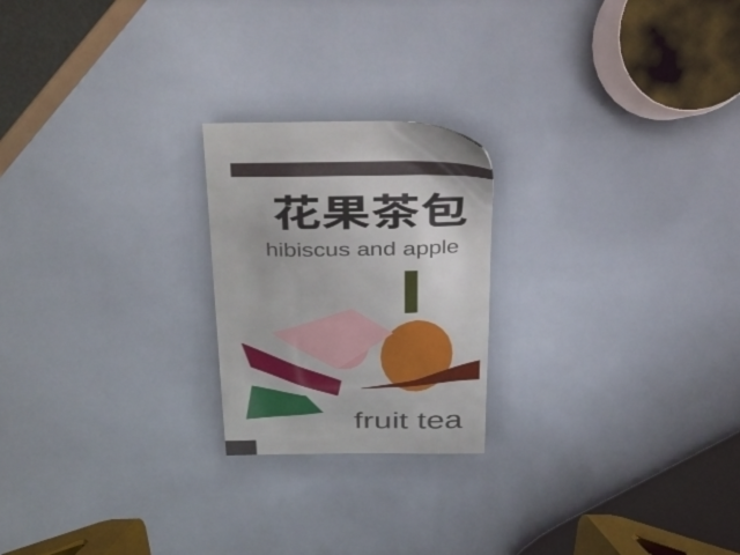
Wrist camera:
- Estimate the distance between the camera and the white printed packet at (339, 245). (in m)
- roughly 0.144 m
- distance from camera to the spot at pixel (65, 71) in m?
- roughly 0.160 m
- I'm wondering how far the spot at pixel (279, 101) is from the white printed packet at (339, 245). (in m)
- roughly 0.038 m
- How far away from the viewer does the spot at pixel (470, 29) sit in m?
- roughly 0.139 m
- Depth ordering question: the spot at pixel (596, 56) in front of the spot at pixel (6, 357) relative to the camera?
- yes
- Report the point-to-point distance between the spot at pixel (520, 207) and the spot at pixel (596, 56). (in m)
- roughly 0.038 m
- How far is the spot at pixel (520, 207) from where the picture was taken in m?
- roughly 0.148 m
